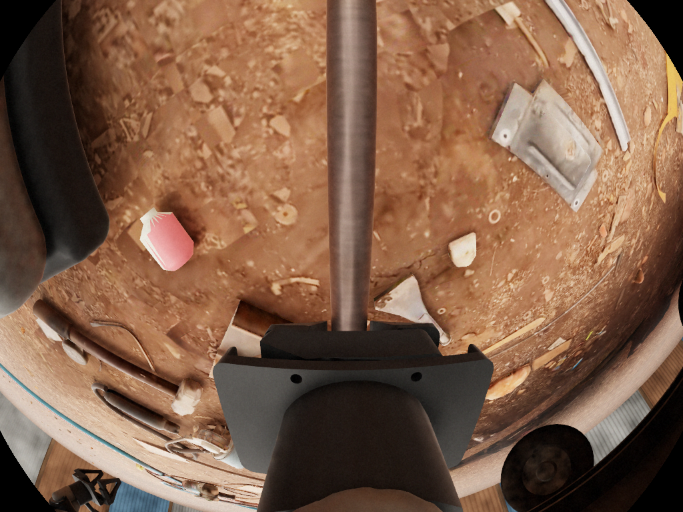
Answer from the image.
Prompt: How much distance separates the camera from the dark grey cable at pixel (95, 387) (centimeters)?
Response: Depth: 37.8 cm.

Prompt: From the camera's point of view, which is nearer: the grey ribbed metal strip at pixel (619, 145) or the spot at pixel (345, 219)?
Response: Looks like the spot at pixel (345, 219).

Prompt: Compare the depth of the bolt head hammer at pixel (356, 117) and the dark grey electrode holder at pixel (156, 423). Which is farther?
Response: Looks like the dark grey electrode holder.

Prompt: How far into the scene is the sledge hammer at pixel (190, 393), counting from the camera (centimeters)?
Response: 33.5 cm.

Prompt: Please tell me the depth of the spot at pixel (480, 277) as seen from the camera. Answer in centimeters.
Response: I'd estimate 29.0 cm.

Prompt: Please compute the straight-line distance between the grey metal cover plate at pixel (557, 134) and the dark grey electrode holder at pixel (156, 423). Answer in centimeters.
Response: That's roughly 84.9 cm.

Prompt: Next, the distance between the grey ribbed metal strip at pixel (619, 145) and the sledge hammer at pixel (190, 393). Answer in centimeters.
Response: approx 75.0 cm

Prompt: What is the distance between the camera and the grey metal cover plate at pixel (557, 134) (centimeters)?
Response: Close to 18.4 cm.

